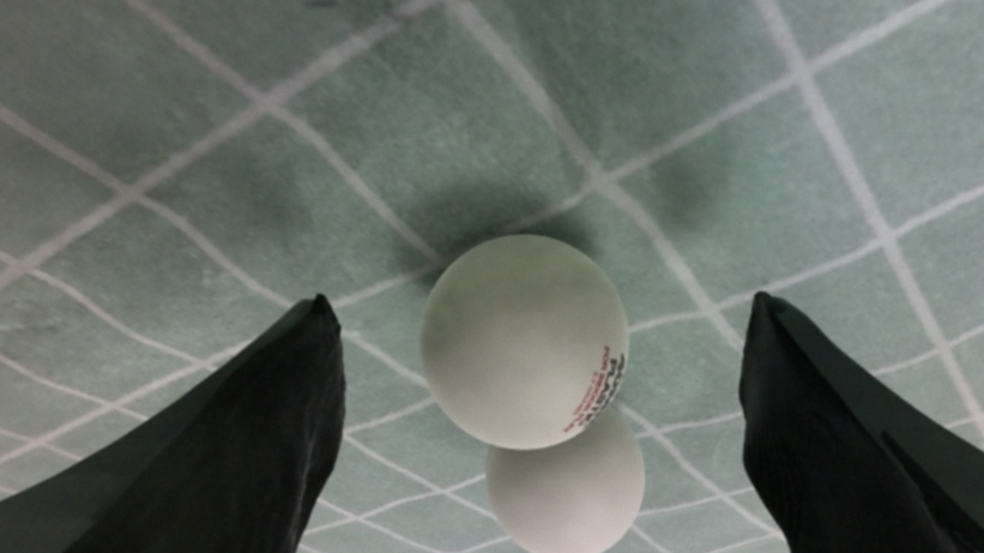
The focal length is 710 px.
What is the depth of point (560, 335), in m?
0.120
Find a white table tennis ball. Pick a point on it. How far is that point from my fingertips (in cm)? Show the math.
Where the fingertips would meet: at (535, 351), depth ≈ 12.6 cm
White table tennis ball: at (483, 355), depth ≈ 11.9 cm
Ahead = object depth − fingertip depth = 11.9 − 12.6 = -0.7 cm
Right of the fingertips ≈ -0.9 cm
Down from the fingertips ≈ -0.1 cm
Distance = √(ahead² + right² + down²) = √((-0.7)² + (-0.9)² + (-0.1)²) = 1.1 cm
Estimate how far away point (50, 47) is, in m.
0.116
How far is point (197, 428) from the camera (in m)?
0.082
